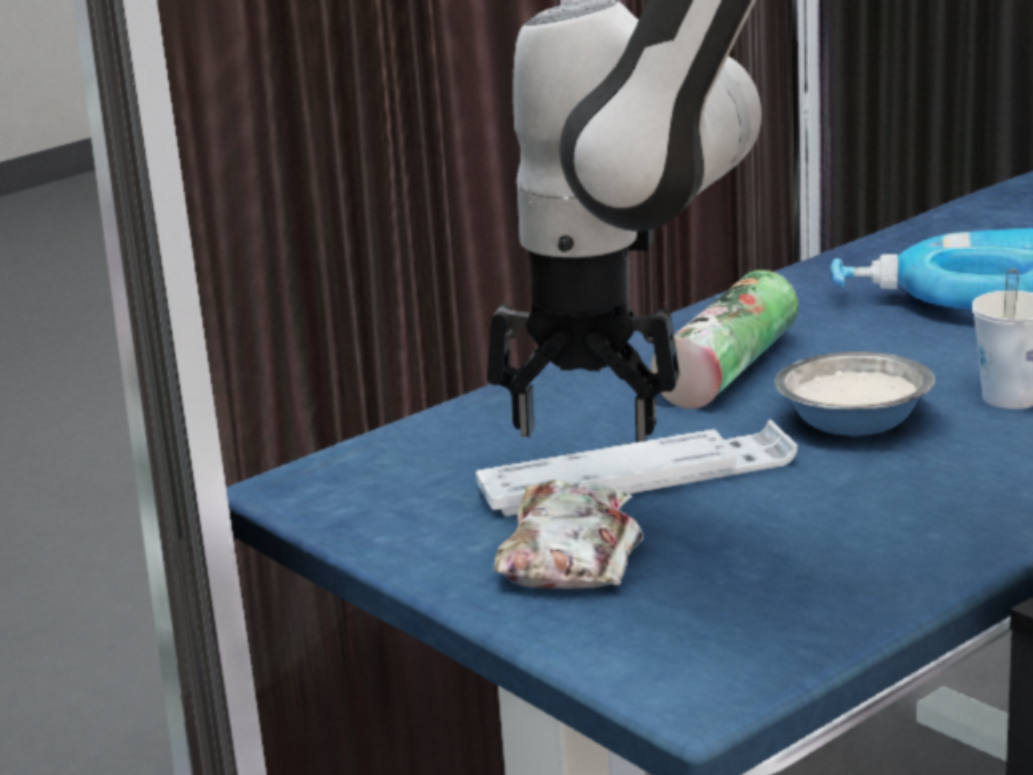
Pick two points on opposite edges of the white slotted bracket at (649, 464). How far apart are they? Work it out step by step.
Real span ~ 27.3 cm
Opposite edges: (483, 494), (791, 440)
Apparent span = sqrt((791 - 483)**2 + (494 - 440)**2) = 313 px
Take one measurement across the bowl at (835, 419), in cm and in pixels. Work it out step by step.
Real span ~ 11.8 cm
Opposite edges: (782, 393), (924, 393)
Apparent span = 924 - 782 = 142 px
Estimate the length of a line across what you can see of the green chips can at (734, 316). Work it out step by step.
Real span ~ 6.6 cm
Opposite edges: (718, 297), (764, 351)
Apparent span = sqrt((764 - 718)**2 + (351 - 297)**2) = 71 px
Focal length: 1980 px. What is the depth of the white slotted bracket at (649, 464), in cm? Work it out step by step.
Depth = focal length * real span / apparent span = 1980 * 27.3 / 313 = 172.7 cm
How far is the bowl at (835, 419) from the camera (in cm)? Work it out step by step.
Depth = focal length * real span / apparent span = 1980 * 11.8 / 142 = 164.5 cm
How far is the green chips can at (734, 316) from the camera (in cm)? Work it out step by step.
Depth = focal length * real span / apparent span = 1980 * 6.6 / 71 = 184.1 cm
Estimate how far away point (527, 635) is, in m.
1.448
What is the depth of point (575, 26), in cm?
139.9
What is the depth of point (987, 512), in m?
1.561
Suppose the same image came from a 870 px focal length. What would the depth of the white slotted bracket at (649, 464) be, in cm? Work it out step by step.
Depth = focal length * real span / apparent span = 870 * 27.3 / 313 = 75.9 cm
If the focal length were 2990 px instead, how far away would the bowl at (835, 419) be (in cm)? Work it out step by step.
Depth = focal length * real span / apparent span = 2990 * 11.8 / 142 = 248.5 cm
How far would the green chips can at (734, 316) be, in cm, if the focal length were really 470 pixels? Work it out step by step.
Depth = focal length * real span / apparent span = 470 * 6.6 / 71 = 43.7 cm
